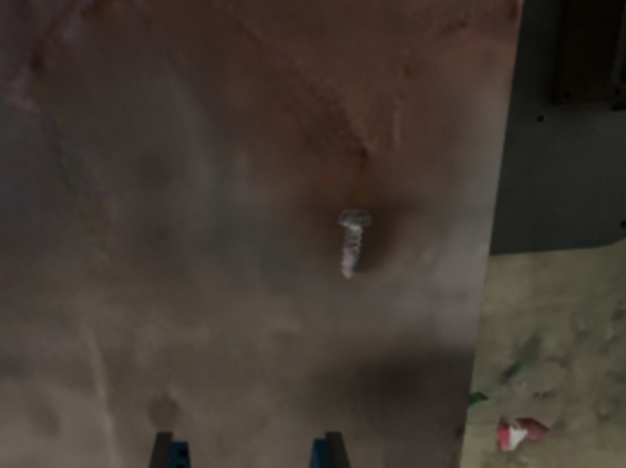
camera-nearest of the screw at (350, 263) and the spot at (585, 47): The screw at (350, 263)
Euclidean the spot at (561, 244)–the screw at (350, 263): 628mm
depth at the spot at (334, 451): 94mm
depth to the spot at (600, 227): 661mm
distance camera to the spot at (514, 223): 635mm
